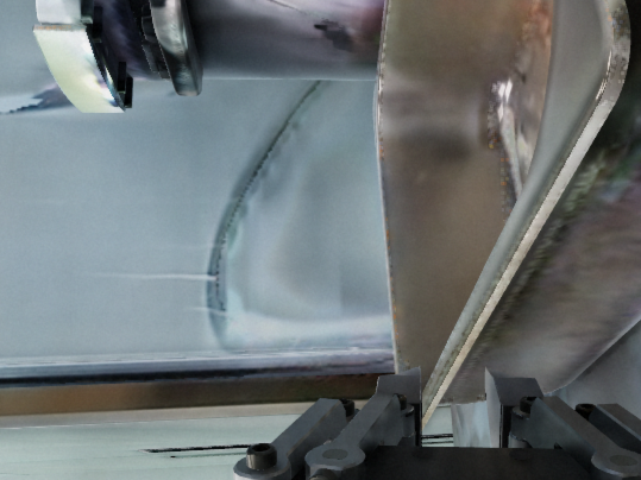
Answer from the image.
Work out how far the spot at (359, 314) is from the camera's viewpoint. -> 75.7 centimetres
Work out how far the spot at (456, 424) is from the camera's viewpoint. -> 66.9 centimetres
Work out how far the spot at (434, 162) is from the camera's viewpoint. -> 48.5 centimetres
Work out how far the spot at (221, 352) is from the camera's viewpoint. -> 74.1 centimetres
